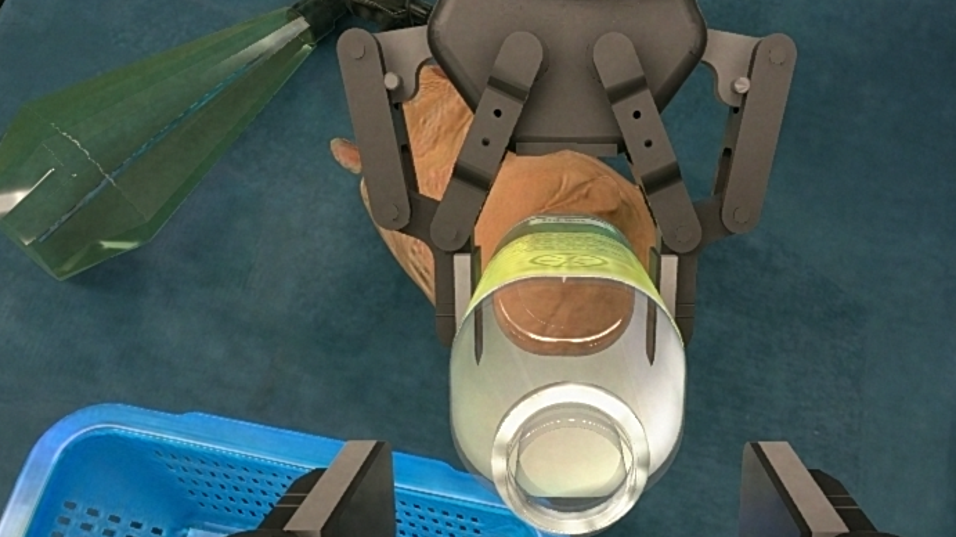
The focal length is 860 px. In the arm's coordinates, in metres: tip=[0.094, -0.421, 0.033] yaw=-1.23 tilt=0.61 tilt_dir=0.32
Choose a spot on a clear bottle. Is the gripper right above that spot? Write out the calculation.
Clear bottle: at (544, 404)
Going straight down, the gripper lands at: (565, 515)
Offset right in the picture: about -0.004 m
Offset up in the picture: about 0.021 m
Picture right, in the arm's axes = (cos(yaw), sin(yaw)) = (cos(-1.23), sin(-1.23)) = (0.334, -0.942)
Picture up, in the arm's axes = (-sin(yaw), cos(yaw)) = (0.942, 0.334)
Move = offset right * picture right + offset up * picture up = -0.004 * (0.334, -0.942) + 0.021 * (0.942, 0.334) = (0.018, 0.011) m
New position = tip + move = (0.094, -0.421) + (0.018, 0.011) = (0.112, -0.410) m
Length of the move = sqrt(0.018^2 + 0.011^2) = 0.021 m
Lined up (within 0.02 m)? 0.021 >= 0.02, so no
